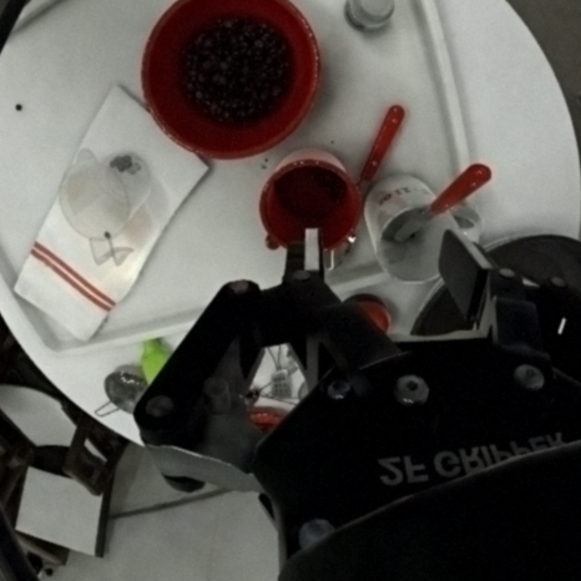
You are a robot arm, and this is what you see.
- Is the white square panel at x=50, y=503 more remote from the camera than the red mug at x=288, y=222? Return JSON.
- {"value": true}
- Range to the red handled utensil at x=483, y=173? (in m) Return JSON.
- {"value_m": 0.219}
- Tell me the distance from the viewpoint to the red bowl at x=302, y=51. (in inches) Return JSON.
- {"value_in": 12.0}
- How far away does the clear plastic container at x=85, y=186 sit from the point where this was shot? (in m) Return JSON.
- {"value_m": 0.375}
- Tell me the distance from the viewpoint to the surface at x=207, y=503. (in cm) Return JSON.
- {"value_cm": 109.8}
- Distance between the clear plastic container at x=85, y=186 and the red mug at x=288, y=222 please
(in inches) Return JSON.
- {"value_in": 8.9}
